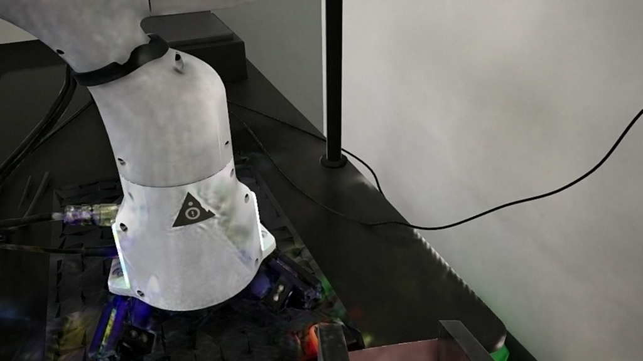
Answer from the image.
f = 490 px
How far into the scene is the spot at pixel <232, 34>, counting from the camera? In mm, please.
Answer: 1132 mm
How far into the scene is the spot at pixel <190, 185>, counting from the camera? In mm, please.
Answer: 446 mm
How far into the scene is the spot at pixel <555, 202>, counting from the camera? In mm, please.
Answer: 1223 mm
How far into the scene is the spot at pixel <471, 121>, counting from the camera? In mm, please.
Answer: 1446 mm
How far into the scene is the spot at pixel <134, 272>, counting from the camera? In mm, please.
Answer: 500 mm
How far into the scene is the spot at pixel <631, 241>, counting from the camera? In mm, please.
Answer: 1055 mm
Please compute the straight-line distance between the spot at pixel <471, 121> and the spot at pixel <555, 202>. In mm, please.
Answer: 349 mm
